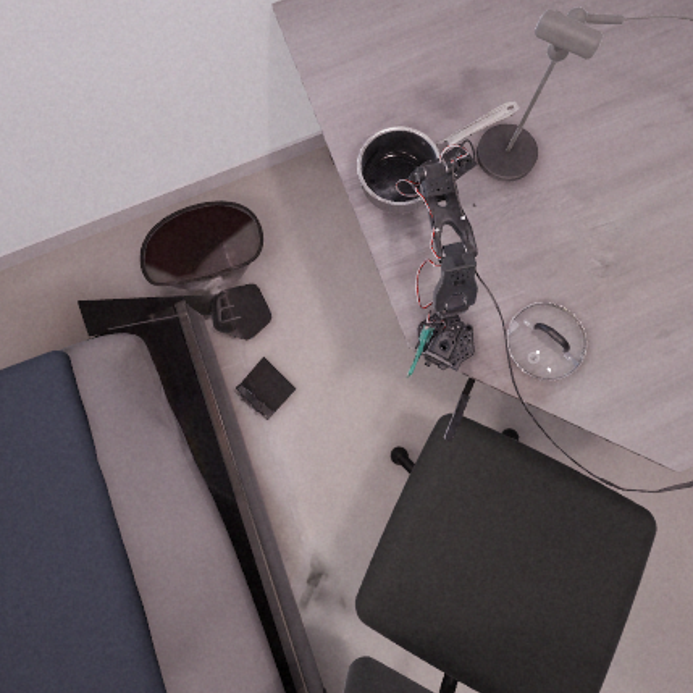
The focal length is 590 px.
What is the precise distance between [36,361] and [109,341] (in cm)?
17.6

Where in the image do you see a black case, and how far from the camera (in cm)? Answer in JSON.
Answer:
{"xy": [272, 385], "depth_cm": 183.4}

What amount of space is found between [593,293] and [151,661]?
1.242 metres

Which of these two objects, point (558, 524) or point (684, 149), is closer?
point (684, 149)

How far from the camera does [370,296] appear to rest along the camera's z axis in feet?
6.133

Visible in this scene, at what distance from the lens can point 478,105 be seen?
1.157 metres

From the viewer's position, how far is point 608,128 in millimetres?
1140

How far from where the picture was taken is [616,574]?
4.100ft

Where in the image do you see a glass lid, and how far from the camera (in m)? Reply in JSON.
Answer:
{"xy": [556, 351], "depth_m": 1.067}

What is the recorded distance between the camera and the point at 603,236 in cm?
111.3

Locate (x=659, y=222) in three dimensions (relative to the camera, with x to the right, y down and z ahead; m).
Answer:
(0.603, -0.241, 1.112)

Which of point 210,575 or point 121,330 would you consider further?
point 121,330

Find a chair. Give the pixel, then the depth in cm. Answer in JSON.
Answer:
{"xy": [472, 516], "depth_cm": 127.1}

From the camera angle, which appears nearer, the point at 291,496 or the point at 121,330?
the point at 121,330

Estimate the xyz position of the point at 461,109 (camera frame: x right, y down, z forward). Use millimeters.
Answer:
(234, -486, 1158)

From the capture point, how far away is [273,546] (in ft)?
5.633

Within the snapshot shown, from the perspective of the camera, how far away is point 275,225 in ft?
6.273

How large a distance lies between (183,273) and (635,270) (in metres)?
1.235

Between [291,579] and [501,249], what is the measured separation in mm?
1162

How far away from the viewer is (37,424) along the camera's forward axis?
1467mm
